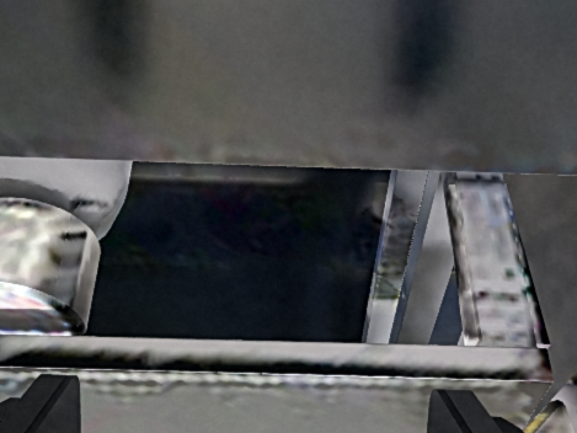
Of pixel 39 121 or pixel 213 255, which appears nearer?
pixel 39 121

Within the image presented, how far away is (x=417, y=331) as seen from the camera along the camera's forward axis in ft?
1.122

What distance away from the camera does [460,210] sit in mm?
229

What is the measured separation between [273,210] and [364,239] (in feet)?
0.184

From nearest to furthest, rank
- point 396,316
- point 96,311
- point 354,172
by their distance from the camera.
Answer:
point 396,316 → point 354,172 → point 96,311

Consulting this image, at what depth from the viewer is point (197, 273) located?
1.500ft

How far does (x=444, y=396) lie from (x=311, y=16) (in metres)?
0.071

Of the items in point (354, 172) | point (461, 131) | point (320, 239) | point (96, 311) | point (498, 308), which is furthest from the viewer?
point (96, 311)

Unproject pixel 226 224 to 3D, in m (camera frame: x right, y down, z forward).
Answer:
(-0.034, 0.004, 0.419)

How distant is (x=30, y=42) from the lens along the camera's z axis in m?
0.131

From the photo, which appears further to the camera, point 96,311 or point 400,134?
point 96,311

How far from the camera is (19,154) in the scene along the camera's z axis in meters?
0.153

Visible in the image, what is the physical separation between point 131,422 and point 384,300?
0.252 meters

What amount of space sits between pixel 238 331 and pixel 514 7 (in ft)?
1.336

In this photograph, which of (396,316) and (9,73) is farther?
(396,316)

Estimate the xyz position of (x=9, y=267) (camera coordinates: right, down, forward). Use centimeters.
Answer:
(-7.5, 1.4, 20.0)

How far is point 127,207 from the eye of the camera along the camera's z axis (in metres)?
0.407

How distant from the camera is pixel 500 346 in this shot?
20.1 centimetres

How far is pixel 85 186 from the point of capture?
229 mm

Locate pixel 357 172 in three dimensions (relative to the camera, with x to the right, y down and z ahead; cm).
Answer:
(3.4, -2.2, 38.5)

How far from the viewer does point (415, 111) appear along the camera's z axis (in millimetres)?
144

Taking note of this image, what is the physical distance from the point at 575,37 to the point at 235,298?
0.366 metres

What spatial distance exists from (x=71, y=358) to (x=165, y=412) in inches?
1.34
